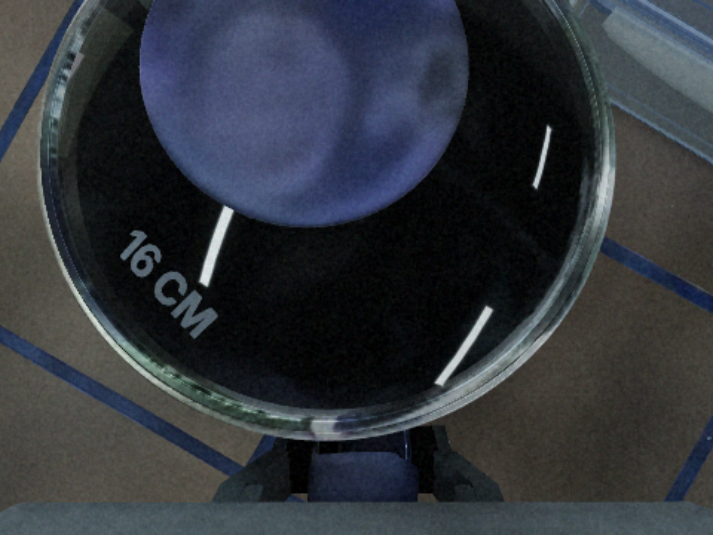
Query: What's the depth of the point at [585, 70] in this frame (cm)?
Result: approximately 11.0 cm
Query: is the point at [39, 382] closer than 50 cm to the camera
Result: yep
Query: Please report the distance between the lens and the point at [372, 52]. Answer in cm.
Result: approximately 7.4 cm
Query: Which has more distance from the camera: the point at [345, 134] or the point at [239, 483]?
Result: the point at [239, 483]
Query: how far away is the point at [447, 70] from the camera in this shot
Answer in cm.
Result: approximately 7.1 cm
Query: the depth at the point at [667, 297] (cm)?
Result: approximately 23.2 cm
